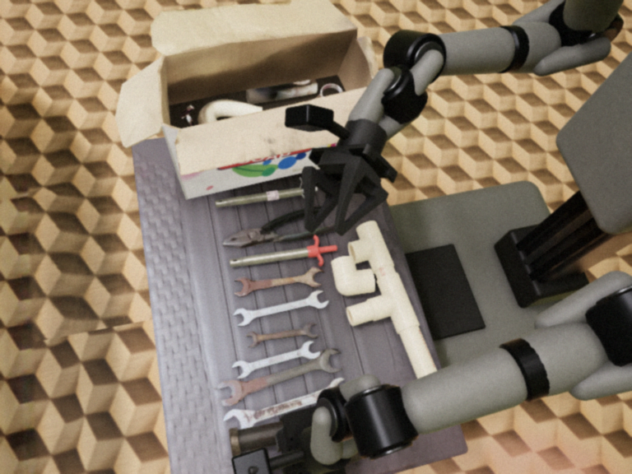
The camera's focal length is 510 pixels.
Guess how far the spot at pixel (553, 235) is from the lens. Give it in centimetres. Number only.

96.7

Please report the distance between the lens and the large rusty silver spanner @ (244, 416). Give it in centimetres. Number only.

73.6

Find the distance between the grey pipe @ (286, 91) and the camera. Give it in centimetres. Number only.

85.6

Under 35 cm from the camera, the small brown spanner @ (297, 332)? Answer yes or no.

no

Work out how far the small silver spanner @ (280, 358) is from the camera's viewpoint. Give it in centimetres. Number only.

77.5

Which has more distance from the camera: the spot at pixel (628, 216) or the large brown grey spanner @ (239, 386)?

large brown grey spanner @ (239, 386)

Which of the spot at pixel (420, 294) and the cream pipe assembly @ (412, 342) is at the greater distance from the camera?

spot at pixel (420, 294)

